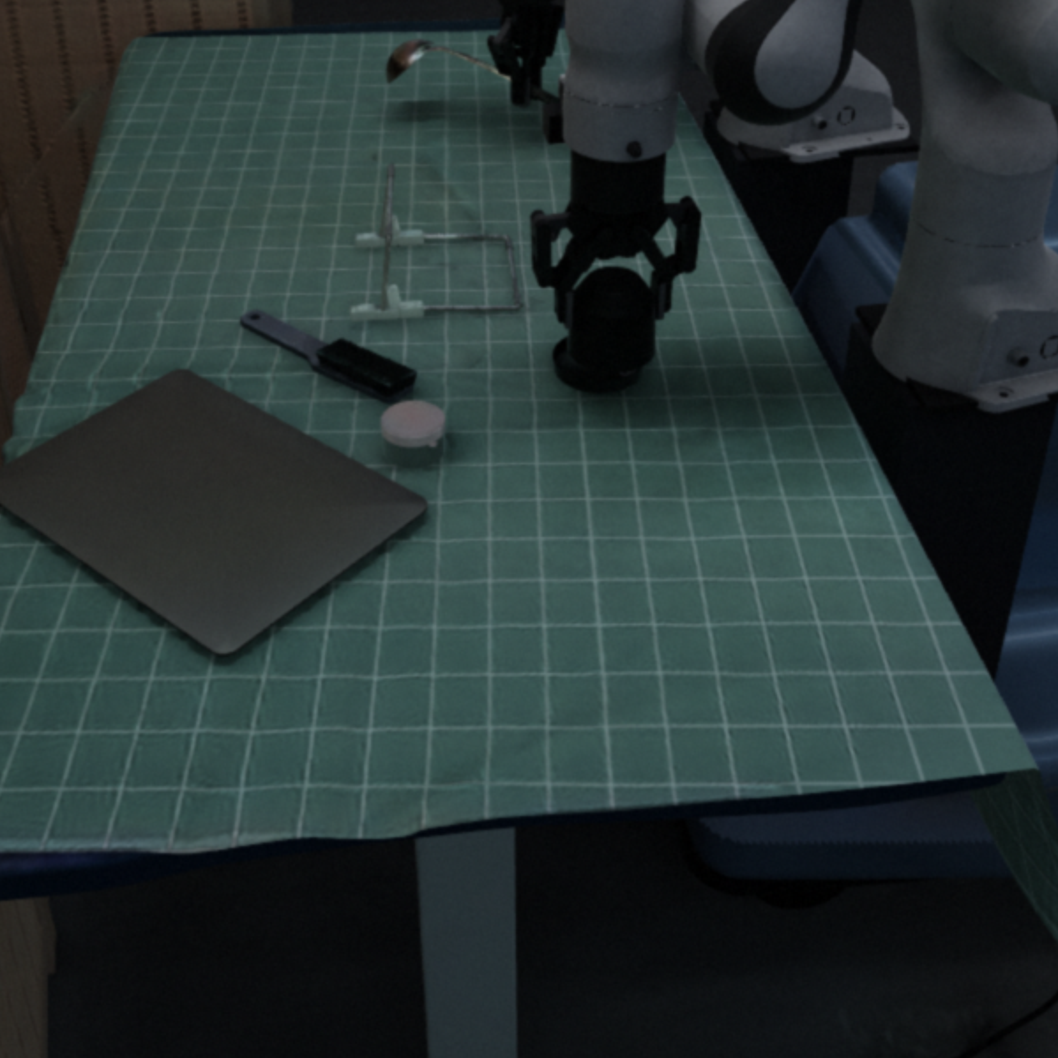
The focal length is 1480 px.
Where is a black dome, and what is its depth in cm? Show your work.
Location: (624, 302)
Edges: (611, 267), (611, 372)
Size in the image = 372 - 267 = 105 px
Real size ≈ 8.9 cm
Distance = focal length × real size / size in the image = 1480 × 8.9 / 105 = 125.4 cm
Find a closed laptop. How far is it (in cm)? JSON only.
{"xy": [129, 511], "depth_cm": 114.1}
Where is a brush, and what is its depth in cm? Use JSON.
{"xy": [322, 359], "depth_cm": 131.7}
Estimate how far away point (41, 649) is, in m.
1.03
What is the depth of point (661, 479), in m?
1.19
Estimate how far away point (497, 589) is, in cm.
108.3
